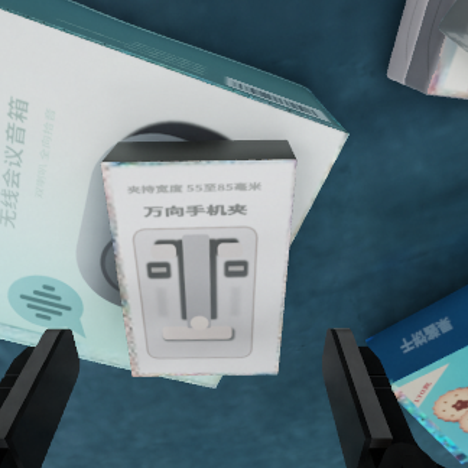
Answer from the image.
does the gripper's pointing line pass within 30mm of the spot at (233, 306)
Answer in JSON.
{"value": true}

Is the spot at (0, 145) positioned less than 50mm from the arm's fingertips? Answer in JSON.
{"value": false}

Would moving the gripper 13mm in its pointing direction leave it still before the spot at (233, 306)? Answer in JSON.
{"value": true}

